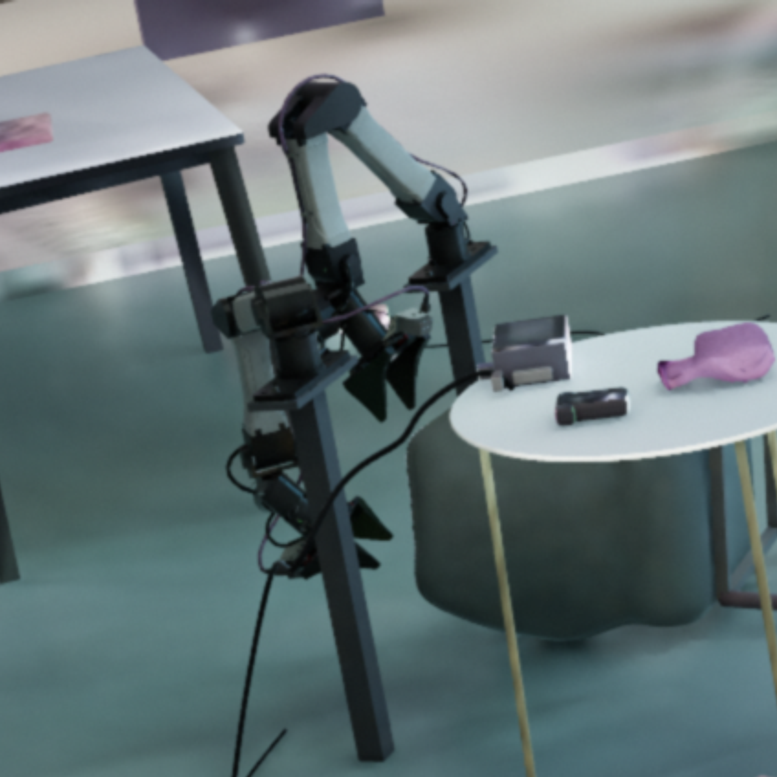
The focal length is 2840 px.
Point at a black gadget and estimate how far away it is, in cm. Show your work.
Pixel: (576, 409)
Edge pixels: (555, 409), (630, 402)
Size in the image = sqrt((630 - 555)^2 + (409 - 402)^2) = 75 px
True size: about 8.9 cm
Depth = focal length * true size / size in the image = 2840 * 8.9 / 75 = 337.0 cm
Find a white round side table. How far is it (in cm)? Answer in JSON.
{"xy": [772, 405], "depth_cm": 334.3}
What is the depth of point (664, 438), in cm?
329.8
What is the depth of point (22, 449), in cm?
624.5
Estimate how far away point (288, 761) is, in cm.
432.4
